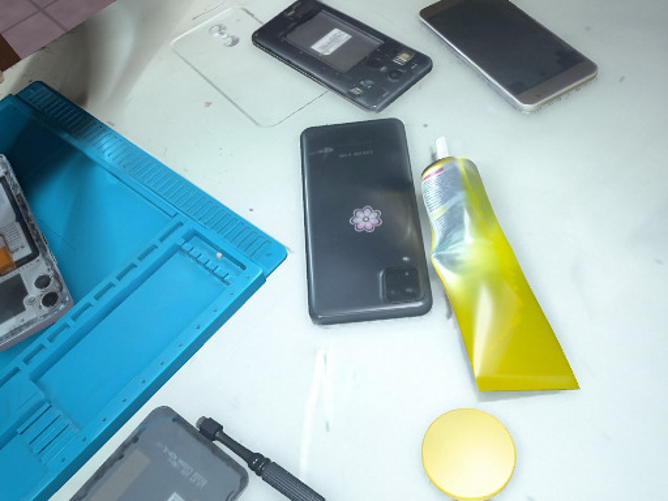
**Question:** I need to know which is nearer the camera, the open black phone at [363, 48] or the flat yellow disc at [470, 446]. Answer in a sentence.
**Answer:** The flat yellow disc is the nearer one.

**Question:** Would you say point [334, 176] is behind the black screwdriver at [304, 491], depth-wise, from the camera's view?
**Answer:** Yes

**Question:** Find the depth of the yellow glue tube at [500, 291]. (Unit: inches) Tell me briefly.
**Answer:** Roughly 16.6 inches.

